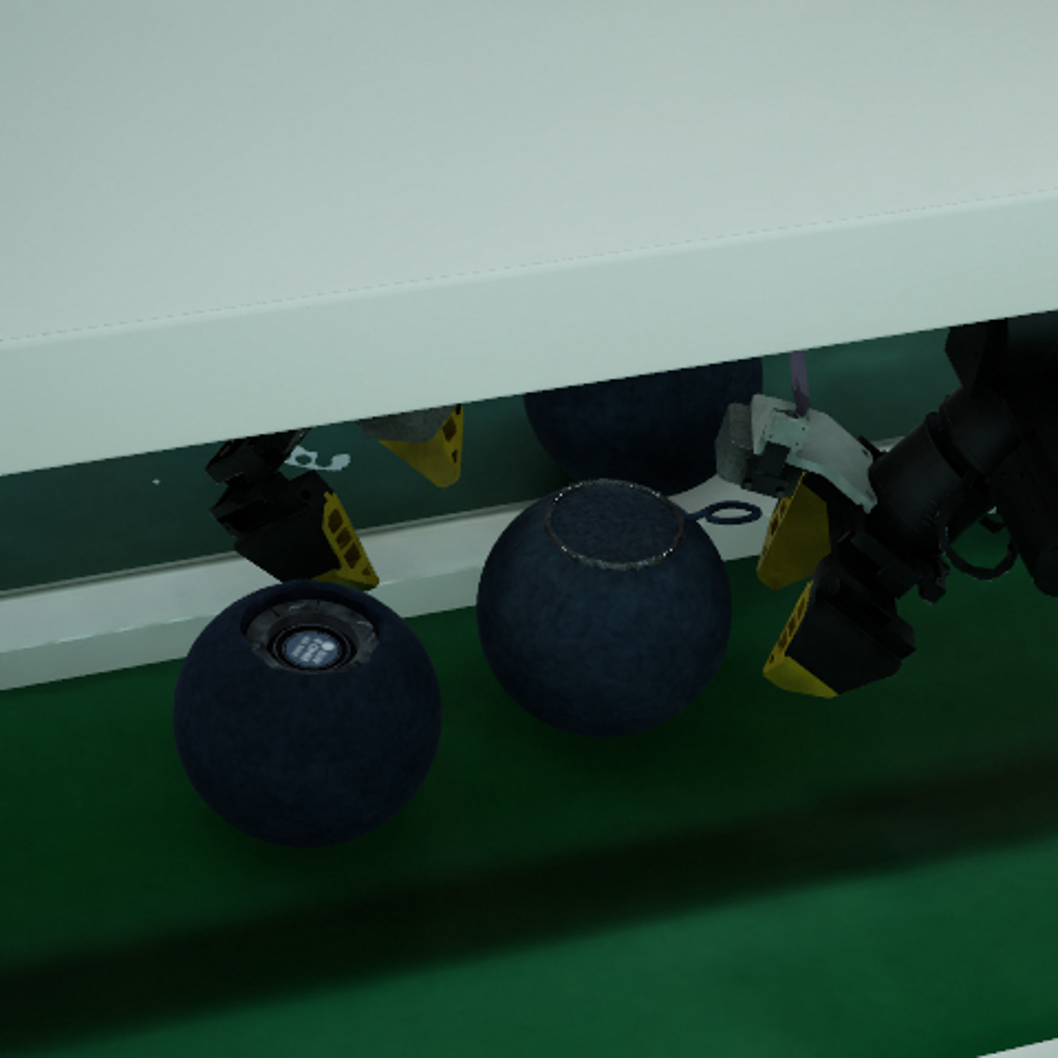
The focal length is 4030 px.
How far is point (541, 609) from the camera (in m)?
2.005
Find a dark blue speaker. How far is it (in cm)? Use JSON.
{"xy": [287, 750], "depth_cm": 190.8}
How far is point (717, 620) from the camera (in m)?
2.036
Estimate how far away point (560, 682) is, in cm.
201.2
